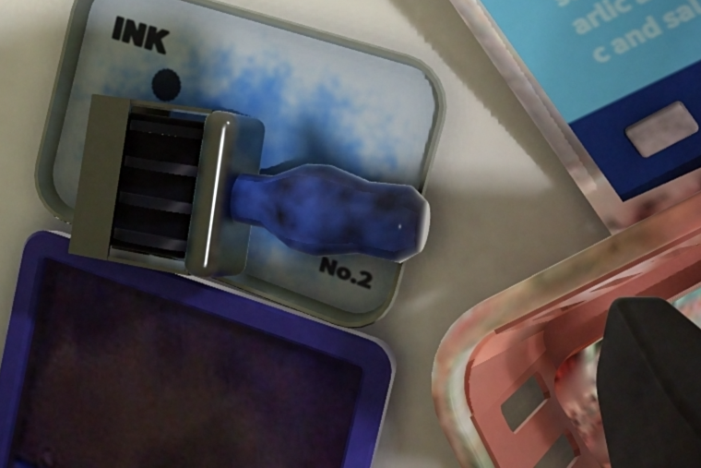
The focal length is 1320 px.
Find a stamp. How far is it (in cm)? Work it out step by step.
Location: (151, 168)
Edges: (80, 174), (428, 227)
Size in the image = √((428 - 80)² + (227 - 174)²) = 352 px
Actual size ≈ 8.7 cm
Depth = focal length · actual size / size in the image = 1320 · 8.7 / 352 = 32.6 cm
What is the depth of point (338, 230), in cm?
30.3
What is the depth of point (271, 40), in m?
0.335
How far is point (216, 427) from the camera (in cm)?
34.1
